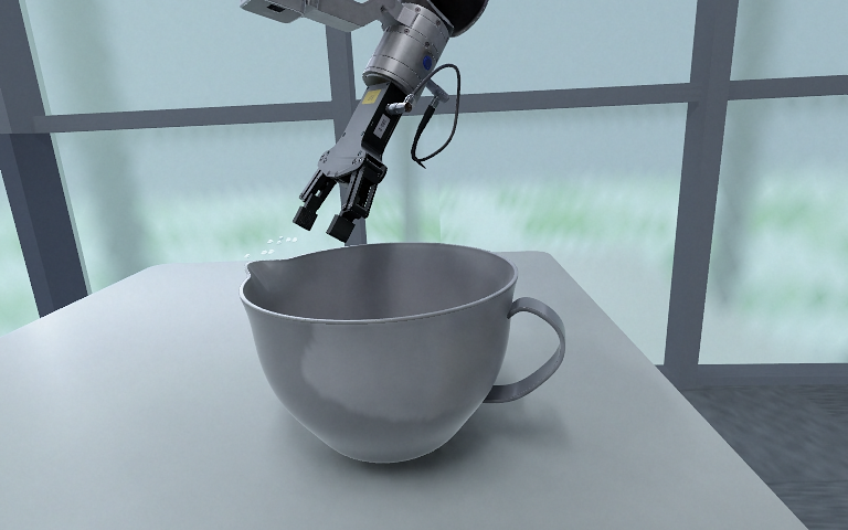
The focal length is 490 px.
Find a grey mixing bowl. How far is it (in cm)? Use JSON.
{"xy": [417, 309], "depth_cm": 47.7}
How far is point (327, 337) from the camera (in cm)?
28.4
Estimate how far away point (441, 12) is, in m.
0.465
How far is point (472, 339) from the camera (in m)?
0.307
